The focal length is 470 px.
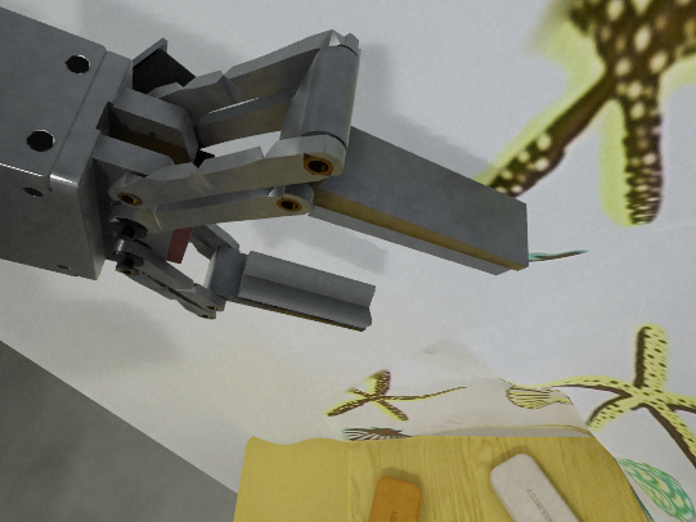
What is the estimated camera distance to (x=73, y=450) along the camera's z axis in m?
1.711

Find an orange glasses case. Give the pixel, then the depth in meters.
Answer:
(387,508), 0.668 meters

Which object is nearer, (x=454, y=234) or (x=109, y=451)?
(x=454, y=234)

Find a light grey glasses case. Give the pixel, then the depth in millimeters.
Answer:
(546, 507), 631 millimeters

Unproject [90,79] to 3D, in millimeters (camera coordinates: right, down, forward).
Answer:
(-63, -44, 109)

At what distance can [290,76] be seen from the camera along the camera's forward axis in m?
0.105

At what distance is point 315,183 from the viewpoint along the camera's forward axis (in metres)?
0.104

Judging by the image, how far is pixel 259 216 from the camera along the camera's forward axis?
11.2 cm

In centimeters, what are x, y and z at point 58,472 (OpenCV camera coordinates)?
(-104.9, 76.5, 167.0)

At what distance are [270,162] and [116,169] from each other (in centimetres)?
4.4

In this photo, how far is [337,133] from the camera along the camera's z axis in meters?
0.088

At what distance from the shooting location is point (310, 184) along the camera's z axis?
0.343 feet

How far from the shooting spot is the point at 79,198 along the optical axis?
0.106m

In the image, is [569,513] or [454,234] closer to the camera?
[454,234]

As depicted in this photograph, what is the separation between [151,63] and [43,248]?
0.069 metres

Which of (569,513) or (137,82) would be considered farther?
(569,513)

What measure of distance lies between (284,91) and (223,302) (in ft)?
0.361

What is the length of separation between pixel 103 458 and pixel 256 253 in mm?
1834

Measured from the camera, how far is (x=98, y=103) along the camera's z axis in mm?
108
